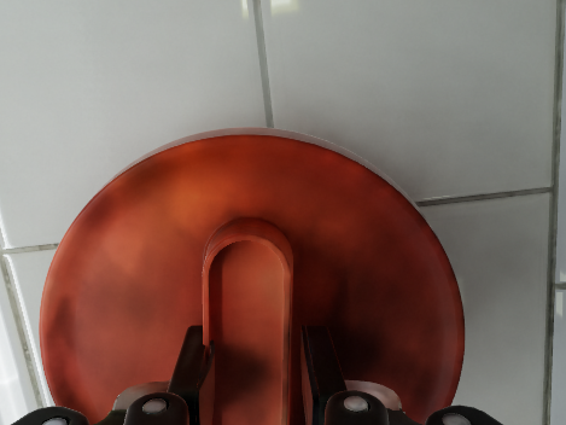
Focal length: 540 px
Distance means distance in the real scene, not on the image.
**Question:** how far point 379,368 from point 109,290
**Answer:** 0.080 m

**Question:** how far point 313,30 from point 134,184
**Answer:** 0.091 m

**Question:** how far point 414,312 from point 25,313
**Answer:** 0.154 m

**Question:** quick check: point 25,313 or point 134,184 closer to cam?
**Answer:** point 134,184

**Question:** Find the depth of point 144,335.
**Answer:** 0.151 m

